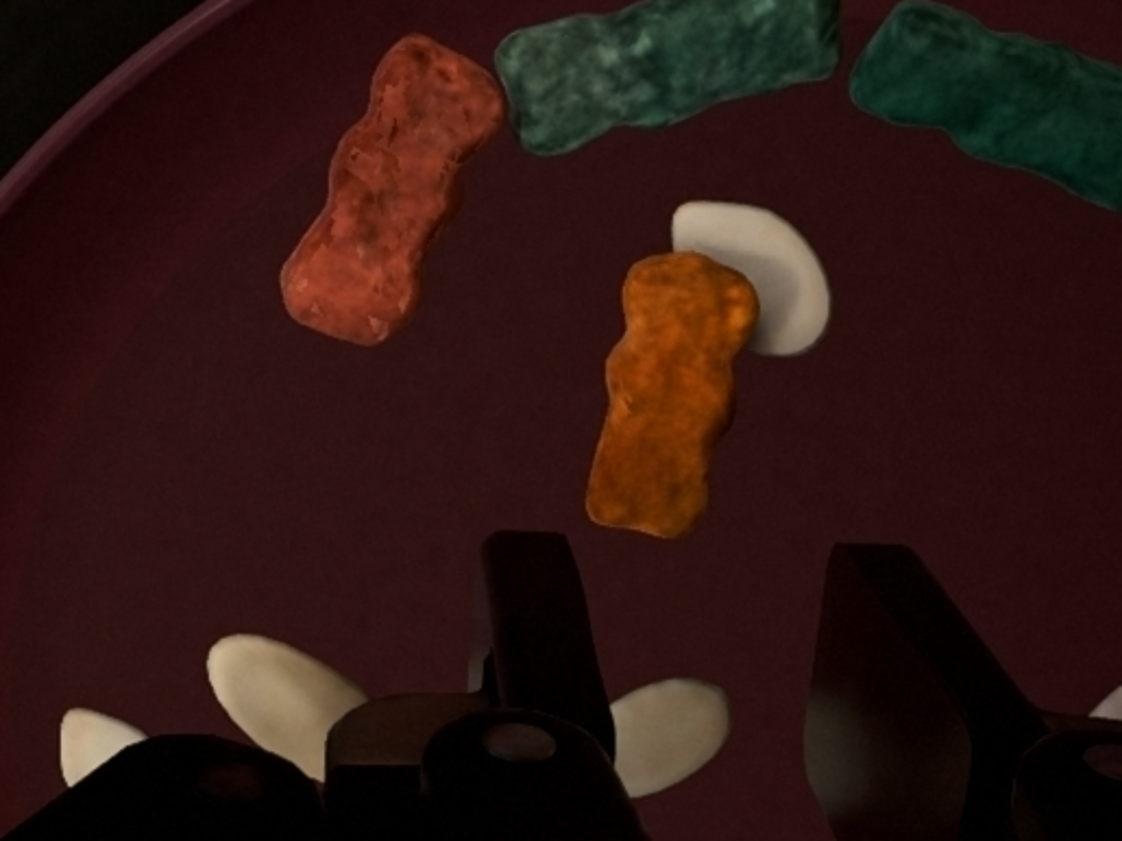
What is the longest dimension of the orange sweet at [700, 312]?
1.1 inches.
Jaw opening for the orange sweet at [700, 312]?
0.5 inches.
Looking at the red gummy candy, how wide is it?
0.5 inches.
From the image, estimate how long the red gummy candy really is.
1.1 inches.
how far the green sweet at [737, 51] from the orange sweet at [700, 312]
0.9 inches.
